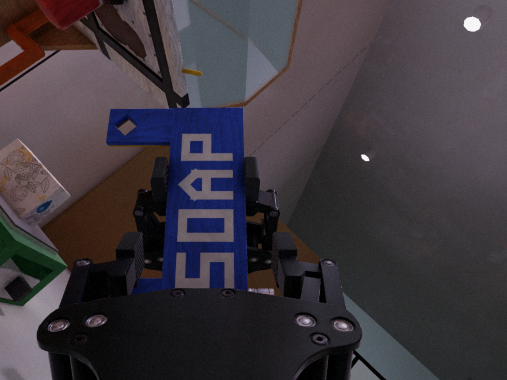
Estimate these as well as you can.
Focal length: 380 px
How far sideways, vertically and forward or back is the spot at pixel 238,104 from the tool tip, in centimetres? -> 2.6 cm to the right, 4.6 cm up, 23.7 cm forward
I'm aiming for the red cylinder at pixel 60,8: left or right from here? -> left
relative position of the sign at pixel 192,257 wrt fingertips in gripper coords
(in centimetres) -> 0.9 cm to the left, 1.4 cm down, 2.0 cm forward
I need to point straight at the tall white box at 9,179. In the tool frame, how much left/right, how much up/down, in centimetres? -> 25.4 cm to the left, 5.1 cm down
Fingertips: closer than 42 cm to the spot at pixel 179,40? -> yes
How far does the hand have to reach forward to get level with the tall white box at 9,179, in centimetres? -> roughly 29.2 cm
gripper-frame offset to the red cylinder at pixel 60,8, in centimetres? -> 10.7 cm to the left, 12.2 cm up, 13.4 cm forward
